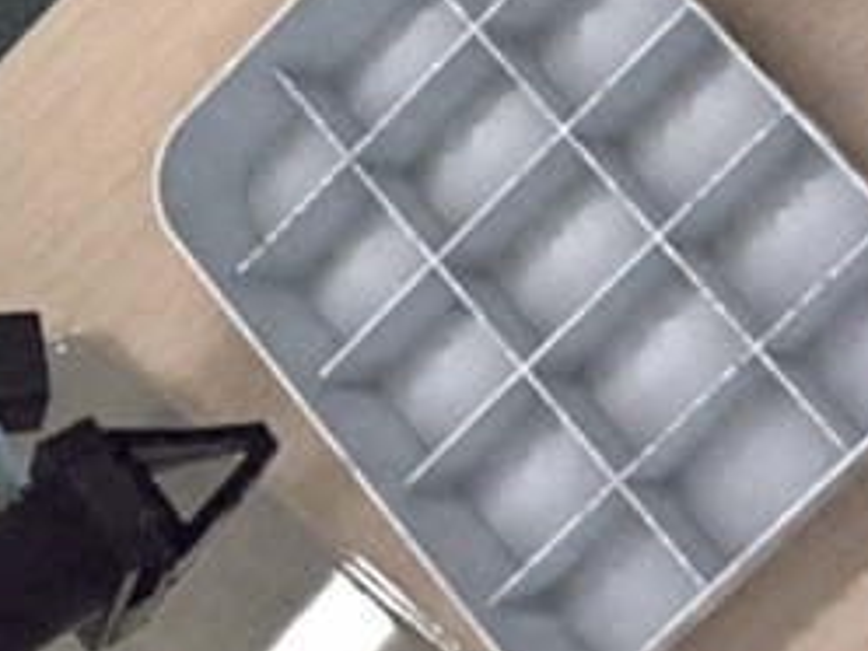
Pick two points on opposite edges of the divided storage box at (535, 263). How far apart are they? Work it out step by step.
Actual size ≈ 24.4 cm
Edge pixels: (336, 450), (755, 58)
Size in the image = √((755 - 336)² + (450 - 58)²) = 574 px
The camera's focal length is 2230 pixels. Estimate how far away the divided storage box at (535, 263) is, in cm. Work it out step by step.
Distance = focal length × actual size / size in the image = 2230 × 24.4 / 574 = 94.8 cm
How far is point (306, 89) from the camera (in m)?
0.991
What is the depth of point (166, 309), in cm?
105.4
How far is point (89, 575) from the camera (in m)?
0.885
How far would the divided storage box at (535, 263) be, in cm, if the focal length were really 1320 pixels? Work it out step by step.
Distance = focal length × actual size / size in the image = 1320 × 24.4 / 574 = 56.1 cm
